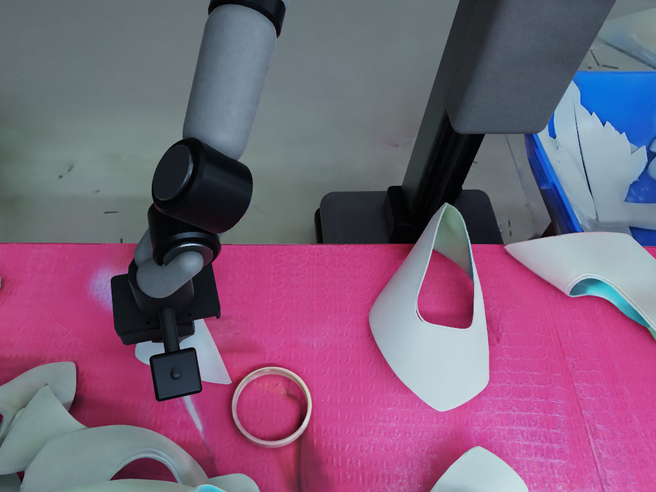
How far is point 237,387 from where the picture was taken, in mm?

about 634 mm

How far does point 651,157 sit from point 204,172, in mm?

about 1278 mm

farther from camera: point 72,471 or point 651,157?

point 651,157

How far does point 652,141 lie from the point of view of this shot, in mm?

about 1370 mm

